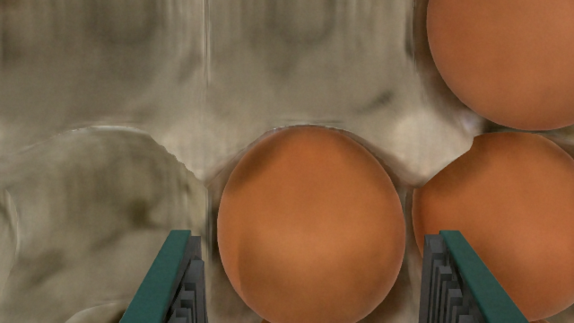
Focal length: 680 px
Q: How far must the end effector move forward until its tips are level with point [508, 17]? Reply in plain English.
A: Looks like 1.1 centimetres.
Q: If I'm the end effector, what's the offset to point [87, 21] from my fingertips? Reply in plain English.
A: Go 5.8 centimetres left, 4.8 centimetres up and 5.7 centimetres forward.
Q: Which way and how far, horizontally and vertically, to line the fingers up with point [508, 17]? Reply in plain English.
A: 3.8 centimetres right and 5.3 centimetres up, then it's aligned.
